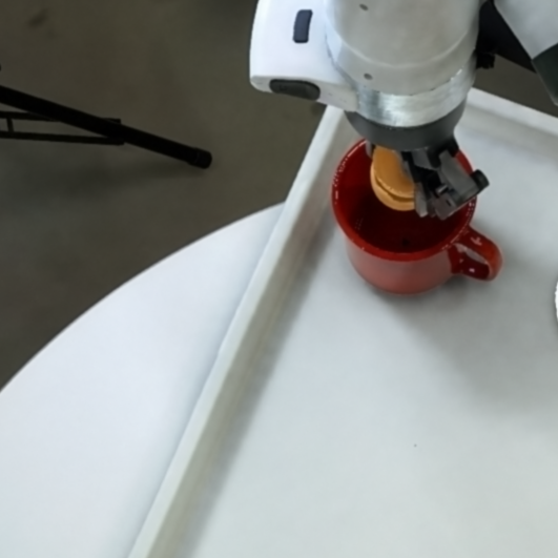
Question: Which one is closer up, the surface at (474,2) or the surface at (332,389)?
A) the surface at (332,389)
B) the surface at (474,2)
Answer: B

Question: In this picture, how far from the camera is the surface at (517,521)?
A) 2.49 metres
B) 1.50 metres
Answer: A

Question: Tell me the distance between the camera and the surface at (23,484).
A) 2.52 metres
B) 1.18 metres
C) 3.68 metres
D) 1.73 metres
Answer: A

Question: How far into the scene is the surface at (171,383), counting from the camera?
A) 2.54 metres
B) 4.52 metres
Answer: A

